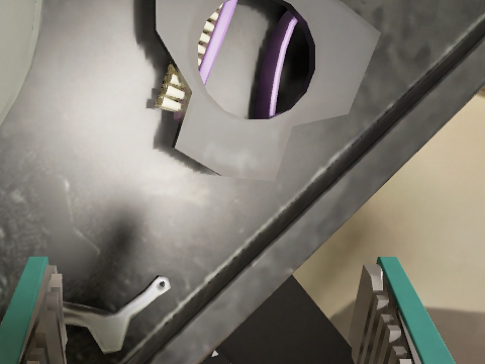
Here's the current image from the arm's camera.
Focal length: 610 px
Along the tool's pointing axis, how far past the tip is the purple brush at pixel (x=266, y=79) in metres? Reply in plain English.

Close to 0.157 metres.

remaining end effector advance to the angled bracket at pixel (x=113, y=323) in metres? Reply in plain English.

0.099 metres from the fingertips.

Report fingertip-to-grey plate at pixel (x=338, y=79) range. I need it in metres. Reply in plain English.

I estimate 0.161 metres.

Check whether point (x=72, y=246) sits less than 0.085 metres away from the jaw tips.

no

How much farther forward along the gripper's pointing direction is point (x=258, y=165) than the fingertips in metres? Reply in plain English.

About 0.124 metres.

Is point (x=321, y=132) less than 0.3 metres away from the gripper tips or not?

yes

